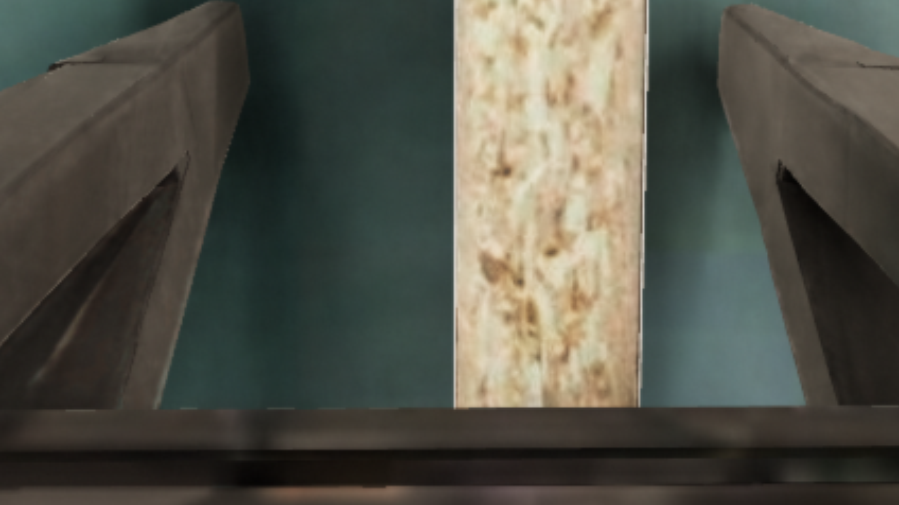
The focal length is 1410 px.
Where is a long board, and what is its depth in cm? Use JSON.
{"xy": [537, 253], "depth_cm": 12.1}
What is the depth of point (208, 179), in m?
0.154
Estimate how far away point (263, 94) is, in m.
0.172
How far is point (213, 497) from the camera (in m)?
0.086
